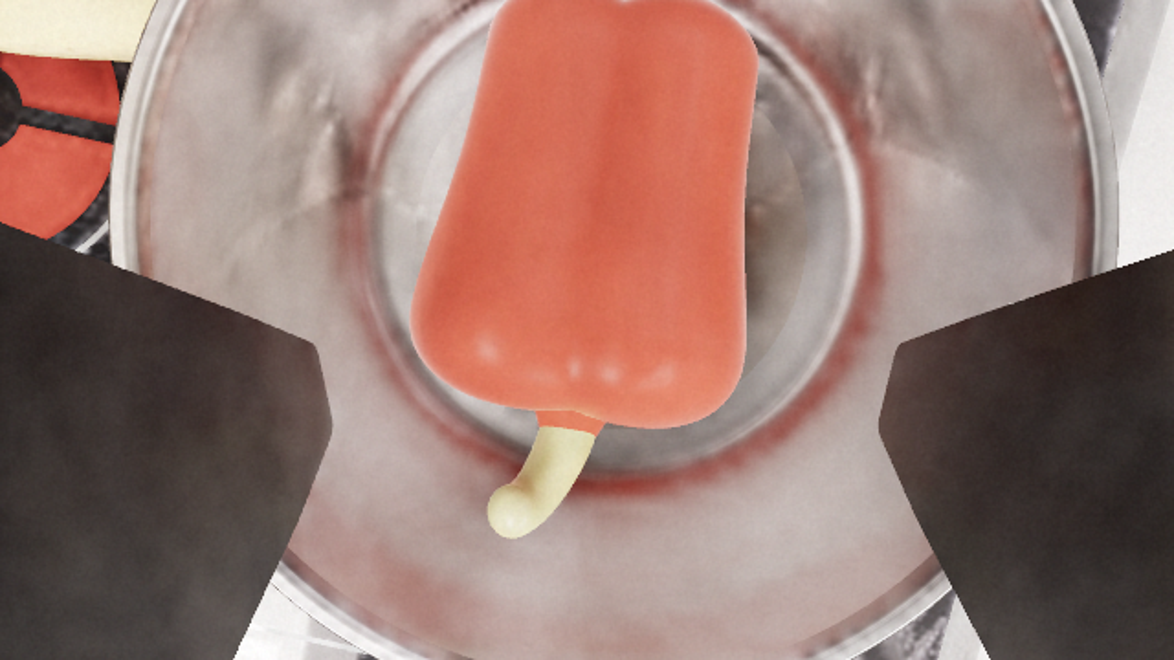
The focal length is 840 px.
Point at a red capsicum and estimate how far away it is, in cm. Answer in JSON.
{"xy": [620, 107], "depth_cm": 10.6}
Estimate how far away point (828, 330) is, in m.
0.147
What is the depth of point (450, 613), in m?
0.117
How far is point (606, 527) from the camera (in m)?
0.144
